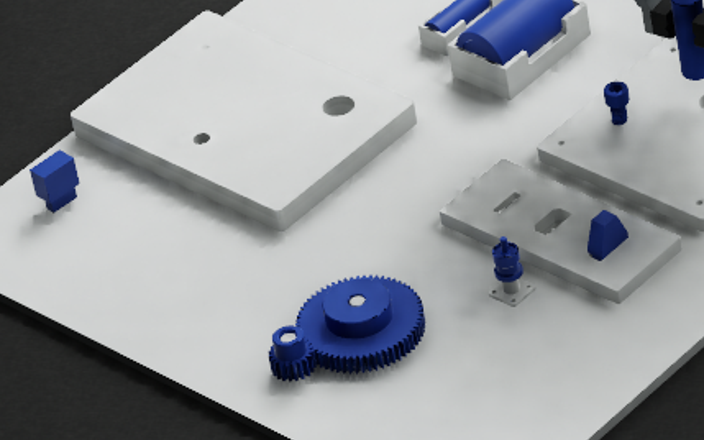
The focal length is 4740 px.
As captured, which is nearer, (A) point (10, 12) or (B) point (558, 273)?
(B) point (558, 273)

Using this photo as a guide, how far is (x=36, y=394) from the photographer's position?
2.33 metres

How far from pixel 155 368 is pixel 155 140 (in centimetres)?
16.5

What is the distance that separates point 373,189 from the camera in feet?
7.89

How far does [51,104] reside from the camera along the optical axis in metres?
2.51

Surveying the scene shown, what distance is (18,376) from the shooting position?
234.4cm

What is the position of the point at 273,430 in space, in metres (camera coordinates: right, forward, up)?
(-0.038, 2.274, -0.101)

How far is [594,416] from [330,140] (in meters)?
0.25

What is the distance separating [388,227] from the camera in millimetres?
2381

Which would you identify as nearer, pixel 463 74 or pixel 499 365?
pixel 499 365

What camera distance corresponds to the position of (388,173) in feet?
7.92

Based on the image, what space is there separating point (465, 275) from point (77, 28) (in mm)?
327

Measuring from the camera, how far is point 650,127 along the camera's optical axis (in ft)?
7.87

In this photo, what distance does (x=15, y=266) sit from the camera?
7.876 ft

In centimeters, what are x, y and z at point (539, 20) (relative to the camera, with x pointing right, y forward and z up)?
(9.7, 245.2, 10.3)

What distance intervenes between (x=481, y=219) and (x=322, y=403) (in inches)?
5.58

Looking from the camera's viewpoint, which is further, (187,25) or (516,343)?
(187,25)
